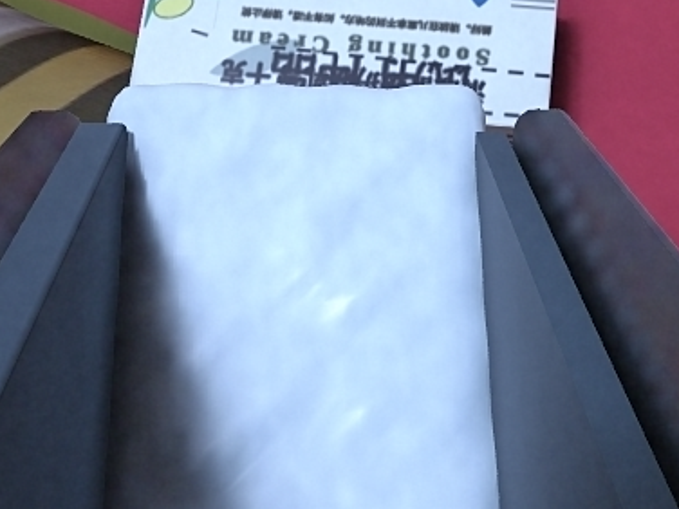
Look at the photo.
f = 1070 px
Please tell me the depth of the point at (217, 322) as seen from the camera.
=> Approximately 2.7 inches.
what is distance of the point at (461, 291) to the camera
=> Approximately 2.7 inches.
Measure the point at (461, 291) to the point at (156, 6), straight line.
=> Approximately 5.3 inches.
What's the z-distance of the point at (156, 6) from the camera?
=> Approximately 7.4 inches.
